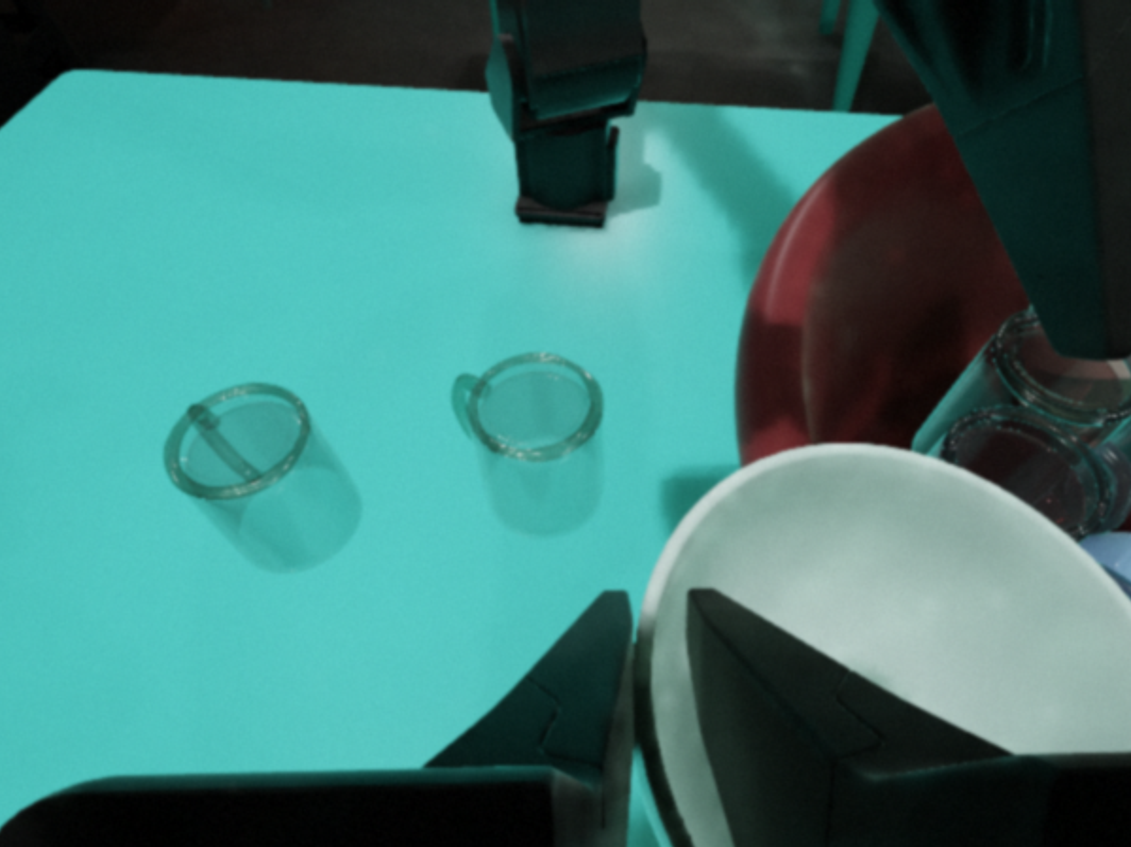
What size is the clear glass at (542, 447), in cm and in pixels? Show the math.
Actual size ≈ 9.4 cm
Opposite edges: (512, 356), (571, 533)
Apparent size = √((571 − 512)² + (533 − 356)²) = 187 px
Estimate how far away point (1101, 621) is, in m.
0.107
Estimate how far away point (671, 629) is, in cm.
12.1
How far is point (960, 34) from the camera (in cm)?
9.2
